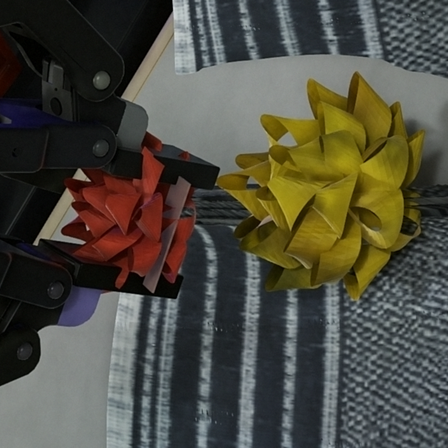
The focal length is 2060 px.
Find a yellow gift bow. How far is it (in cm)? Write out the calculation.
Position in the image: (298, 221)
Edges: (262, 257), (401, 109)
Size in pixels = sqrt((401 - 262)**2 + (257 - 109)**2) = 203 px
Physical size ~ 6.3 cm
Distance = focal length * physical size / size in pixels = 2060 * 6.3 / 203 = 63.9 cm
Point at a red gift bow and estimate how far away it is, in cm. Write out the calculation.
Position in the image: (128, 219)
Edges: (76, 254), (193, 187)
Size in pixels = sqrt((193 - 76)**2 + (254 - 187)**2) = 135 px
Physical size ~ 3.8 cm
Distance = focal length * physical size / size in pixels = 2060 * 3.8 / 135 = 58.0 cm
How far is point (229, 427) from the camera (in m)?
0.694
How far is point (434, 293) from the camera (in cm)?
63.3
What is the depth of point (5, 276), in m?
0.538
